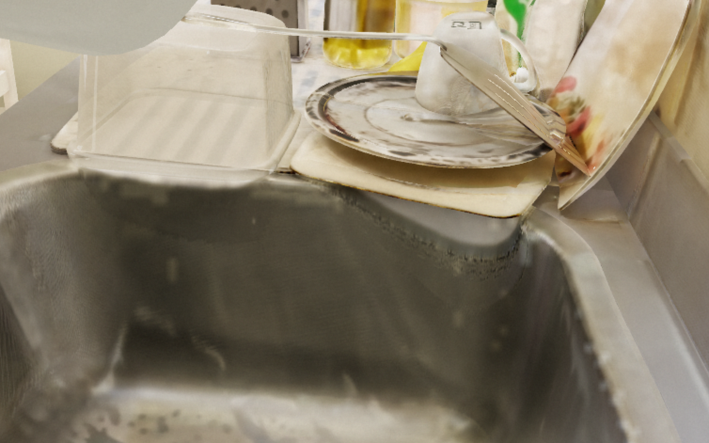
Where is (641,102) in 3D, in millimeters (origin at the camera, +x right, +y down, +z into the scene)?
(214, -88, 576)

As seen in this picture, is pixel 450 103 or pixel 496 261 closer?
pixel 496 261

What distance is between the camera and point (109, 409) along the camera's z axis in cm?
67.4

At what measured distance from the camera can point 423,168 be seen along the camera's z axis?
24.43 inches

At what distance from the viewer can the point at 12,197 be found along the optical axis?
0.581 meters

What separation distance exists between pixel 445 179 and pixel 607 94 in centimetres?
16.3

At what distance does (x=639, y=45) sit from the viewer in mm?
611

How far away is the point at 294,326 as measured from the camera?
66.8 cm

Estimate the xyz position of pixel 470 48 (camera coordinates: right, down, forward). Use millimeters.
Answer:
(99, -148, 660)

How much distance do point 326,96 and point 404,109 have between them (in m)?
0.071

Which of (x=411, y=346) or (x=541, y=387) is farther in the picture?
(x=411, y=346)

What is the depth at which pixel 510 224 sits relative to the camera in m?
0.593

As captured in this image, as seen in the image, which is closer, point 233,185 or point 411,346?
point 233,185

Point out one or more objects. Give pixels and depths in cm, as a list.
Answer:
- white floral dish (617,68): 64.5 cm
- spatula (502,95): 61.2 cm

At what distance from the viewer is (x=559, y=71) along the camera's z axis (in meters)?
0.727

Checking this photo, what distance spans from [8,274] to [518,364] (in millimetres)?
414

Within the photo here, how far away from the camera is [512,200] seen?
58.3 cm

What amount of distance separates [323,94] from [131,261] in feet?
0.738
